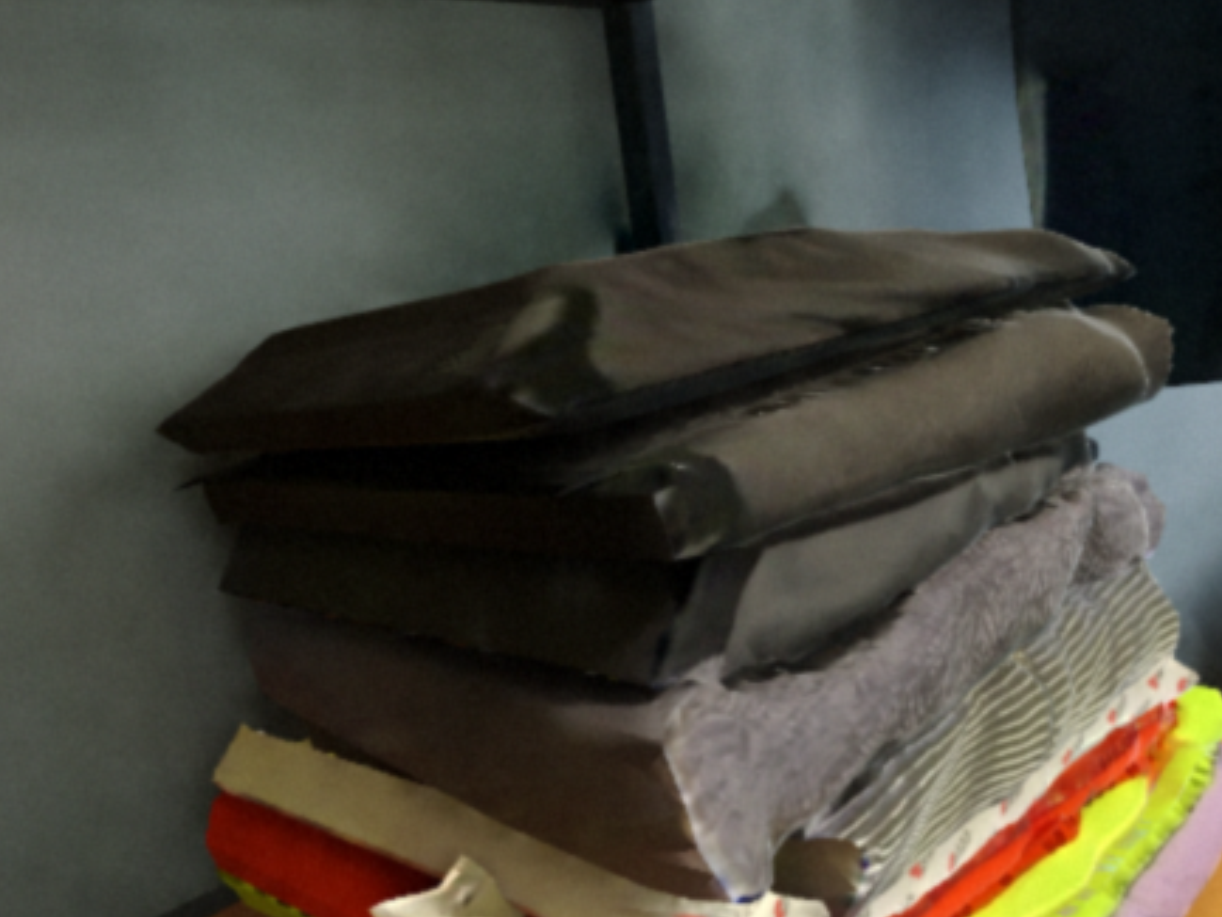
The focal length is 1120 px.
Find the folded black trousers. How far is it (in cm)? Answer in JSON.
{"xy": [811, 311], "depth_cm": 26.8}
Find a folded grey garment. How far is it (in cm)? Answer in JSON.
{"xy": [763, 766], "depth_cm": 21.5}
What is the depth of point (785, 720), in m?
0.219
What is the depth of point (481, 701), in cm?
25.8
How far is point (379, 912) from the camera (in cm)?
27.1
